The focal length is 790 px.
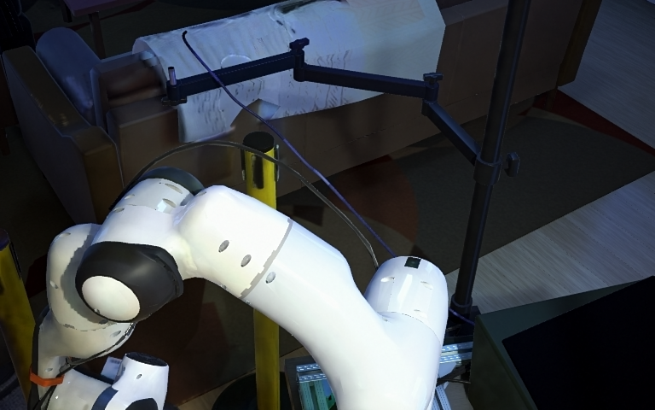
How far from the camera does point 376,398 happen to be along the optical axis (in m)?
0.856

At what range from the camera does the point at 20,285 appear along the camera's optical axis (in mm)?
1477

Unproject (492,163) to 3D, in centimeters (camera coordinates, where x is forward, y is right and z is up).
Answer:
(125.0, 26.0, 6.5)

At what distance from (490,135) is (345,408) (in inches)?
20.82

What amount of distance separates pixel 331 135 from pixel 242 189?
37.1cm

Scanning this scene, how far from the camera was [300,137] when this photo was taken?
107.92 inches

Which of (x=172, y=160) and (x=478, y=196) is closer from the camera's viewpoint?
(x=478, y=196)

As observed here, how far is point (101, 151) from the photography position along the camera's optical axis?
226.1cm

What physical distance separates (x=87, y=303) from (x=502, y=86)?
655 mm

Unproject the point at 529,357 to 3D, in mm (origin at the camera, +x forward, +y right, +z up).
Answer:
(1188, 302, -228)

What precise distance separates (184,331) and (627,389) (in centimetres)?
169.1

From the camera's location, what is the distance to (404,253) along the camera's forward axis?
9.499ft

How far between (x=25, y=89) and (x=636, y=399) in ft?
7.233

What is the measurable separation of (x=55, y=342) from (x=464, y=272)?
70.4 cm

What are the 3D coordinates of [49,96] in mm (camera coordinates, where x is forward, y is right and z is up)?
(2598, -911, 353)

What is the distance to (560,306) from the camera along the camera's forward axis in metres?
1.274

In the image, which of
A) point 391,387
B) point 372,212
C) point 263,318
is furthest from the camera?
point 372,212

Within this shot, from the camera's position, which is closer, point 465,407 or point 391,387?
point 391,387

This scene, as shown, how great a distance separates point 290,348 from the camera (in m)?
2.536

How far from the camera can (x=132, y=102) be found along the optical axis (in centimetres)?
237.5

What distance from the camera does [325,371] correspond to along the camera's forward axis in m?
0.908

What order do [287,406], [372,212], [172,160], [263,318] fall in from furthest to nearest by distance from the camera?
[372,212] → [172,160] → [287,406] → [263,318]

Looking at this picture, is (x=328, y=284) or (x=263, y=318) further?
(x=263, y=318)
